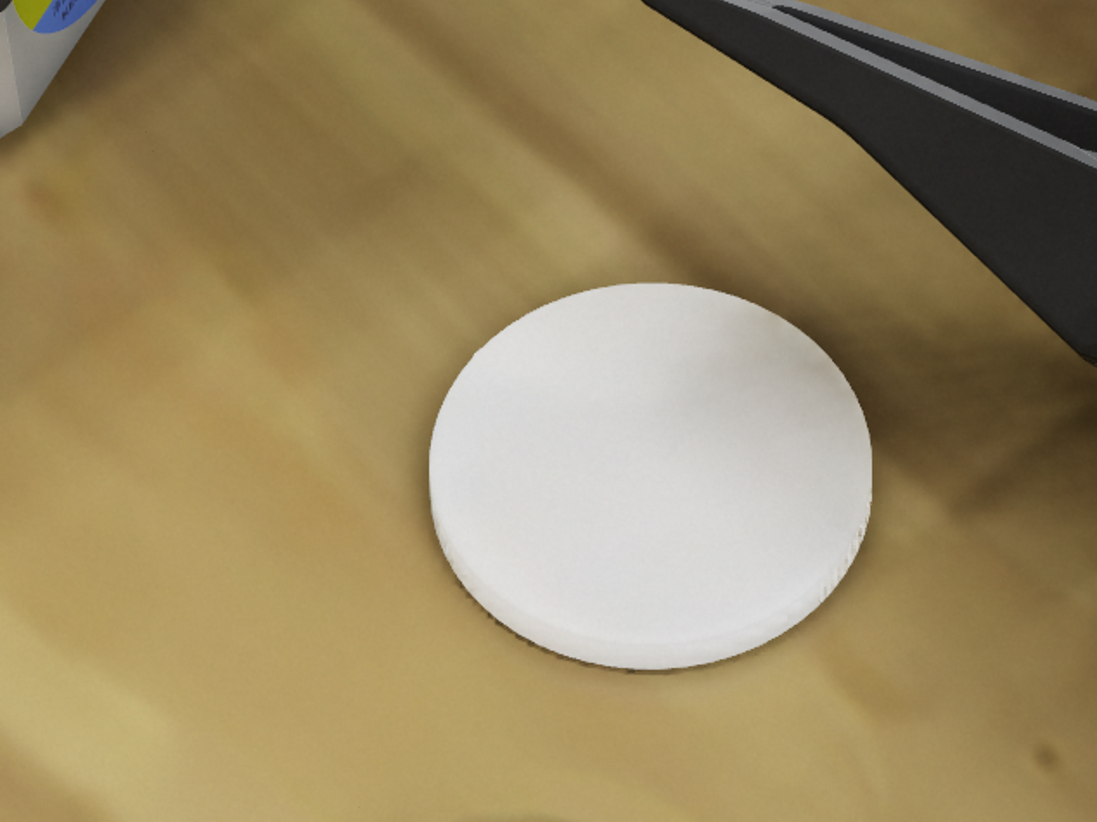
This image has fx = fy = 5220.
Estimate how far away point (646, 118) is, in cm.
68.3
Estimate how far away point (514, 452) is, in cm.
64.3
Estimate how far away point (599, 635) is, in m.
0.63
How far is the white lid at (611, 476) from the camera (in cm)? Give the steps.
Real size: about 5.4 cm
Edge pixels: (429, 476), (871, 476)
Size in pixels = 871 - 429 = 442 px
Depth = focal length * real size / size in pixels = 5220 * 5.4 / 442 = 63.8 cm
